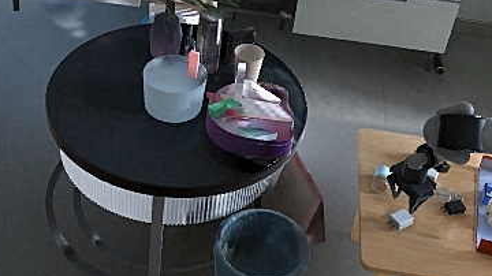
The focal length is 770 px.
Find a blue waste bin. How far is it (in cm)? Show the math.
Position in the image: (269, 256)
Endpoints: (214, 274), (303, 274)
Apparent size = 303 - 214 = 89 px
Physical size: about 23.0 cm
Depth = focal length * physical size / apparent size = 770 * 23.0 / 89 = 199.0 cm
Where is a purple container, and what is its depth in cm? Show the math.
Position in the image: (260, 104)
Endpoints: (208, 109), (292, 112)
Apparent size = sqrt((292 - 208)^2 + (112 - 109)^2) = 84 px
Physical size: about 23.2 cm
Depth = focal length * physical size / apparent size = 770 * 23.2 / 84 = 212.7 cm
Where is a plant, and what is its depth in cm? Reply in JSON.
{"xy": [171, 40], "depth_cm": 223.8}
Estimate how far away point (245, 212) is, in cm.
205.3
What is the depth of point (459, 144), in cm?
140.5
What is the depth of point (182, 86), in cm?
204.7
